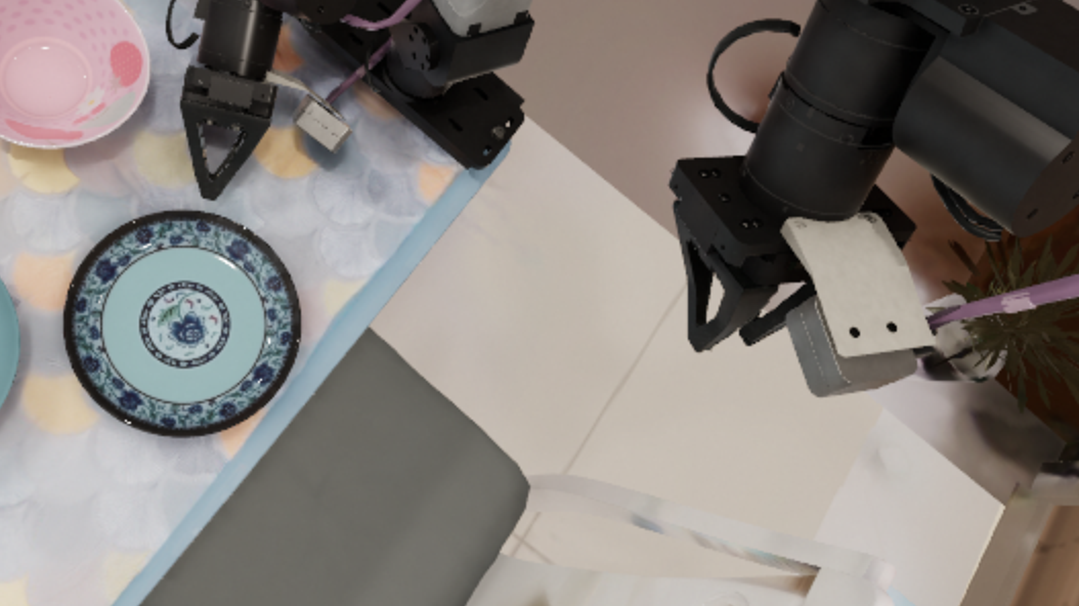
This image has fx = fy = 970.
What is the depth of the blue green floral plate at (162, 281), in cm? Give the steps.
Physical size ≈ 17.9 cm
Opposite edges: (63, 323), (300, 323)
Size in pixels = 300 − 63 = 237 px
Depth = focal length × physical size ÷ size in pixels = 970 × 17.9 ÷ 237 = 73.3 cm
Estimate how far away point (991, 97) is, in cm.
34.9
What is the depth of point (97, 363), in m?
0.744
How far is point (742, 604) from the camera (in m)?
0.836
